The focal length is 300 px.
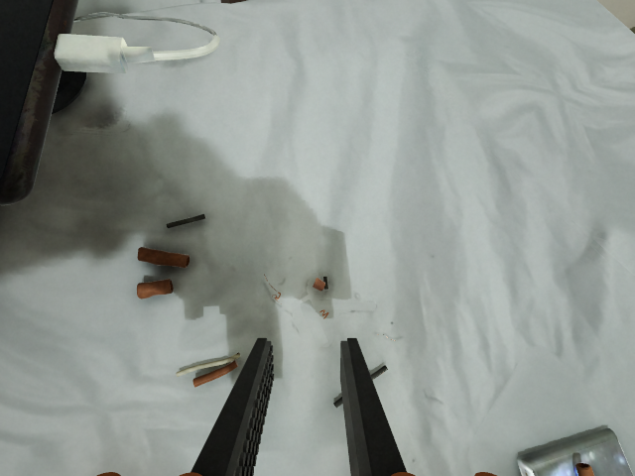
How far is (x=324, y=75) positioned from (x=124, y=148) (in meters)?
0.165

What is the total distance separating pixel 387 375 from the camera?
0.582ft

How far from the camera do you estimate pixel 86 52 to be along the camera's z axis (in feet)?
0.368

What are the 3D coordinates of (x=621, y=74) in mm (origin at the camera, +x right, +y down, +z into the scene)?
(328, -176, 319)

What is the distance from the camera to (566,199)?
24.6 cm

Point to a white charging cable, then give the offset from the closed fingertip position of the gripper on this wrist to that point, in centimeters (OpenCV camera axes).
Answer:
(215,42), offset (-4.2, -14.7, -0.1)

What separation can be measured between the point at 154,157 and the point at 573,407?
1.048 feet

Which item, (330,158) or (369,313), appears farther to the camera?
(330,158)

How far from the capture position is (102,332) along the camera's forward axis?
161 millimetres

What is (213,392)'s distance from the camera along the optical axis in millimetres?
160

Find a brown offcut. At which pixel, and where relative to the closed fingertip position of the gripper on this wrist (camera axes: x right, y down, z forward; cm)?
[197,382], offset (-5.8, 2.0, 1.9)

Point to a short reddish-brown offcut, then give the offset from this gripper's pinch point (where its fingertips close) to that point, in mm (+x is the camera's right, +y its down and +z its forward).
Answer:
[141,287], offset (-93, -30, 27)

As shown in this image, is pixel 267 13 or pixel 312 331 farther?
pixel 267 13

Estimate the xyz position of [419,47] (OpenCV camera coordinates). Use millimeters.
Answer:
(97, -182, 281)

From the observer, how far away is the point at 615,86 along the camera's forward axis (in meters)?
0.310

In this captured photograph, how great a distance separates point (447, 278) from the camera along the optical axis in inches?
8.07

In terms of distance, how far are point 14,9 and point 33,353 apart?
0.510 feet

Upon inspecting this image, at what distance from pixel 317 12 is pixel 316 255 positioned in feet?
0.772

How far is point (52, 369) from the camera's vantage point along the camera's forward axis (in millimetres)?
152

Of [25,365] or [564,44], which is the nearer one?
[25,365]
